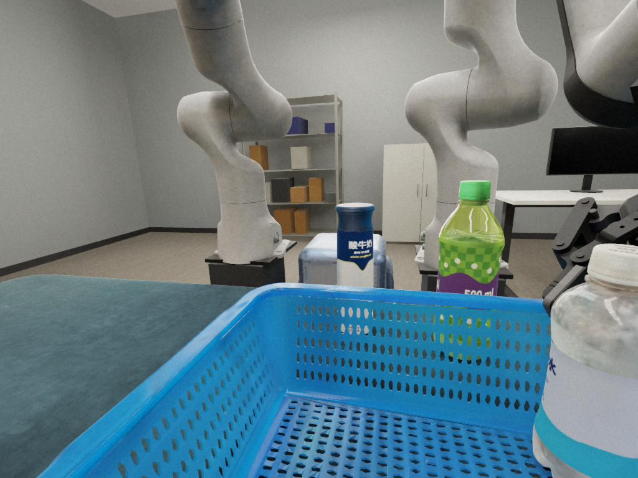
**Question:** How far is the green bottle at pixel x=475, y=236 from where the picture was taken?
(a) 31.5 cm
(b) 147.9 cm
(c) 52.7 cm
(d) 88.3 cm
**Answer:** a

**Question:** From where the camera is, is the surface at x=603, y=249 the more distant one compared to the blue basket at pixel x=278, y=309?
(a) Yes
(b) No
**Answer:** b

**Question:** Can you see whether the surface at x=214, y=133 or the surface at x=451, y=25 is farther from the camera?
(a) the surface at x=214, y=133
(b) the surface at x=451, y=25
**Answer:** a

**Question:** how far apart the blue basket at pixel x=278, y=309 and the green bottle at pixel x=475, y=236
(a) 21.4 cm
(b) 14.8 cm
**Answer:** a

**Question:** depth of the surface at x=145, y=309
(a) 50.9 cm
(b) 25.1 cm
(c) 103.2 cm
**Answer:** a

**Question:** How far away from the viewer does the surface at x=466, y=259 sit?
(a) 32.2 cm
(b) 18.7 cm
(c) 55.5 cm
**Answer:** a

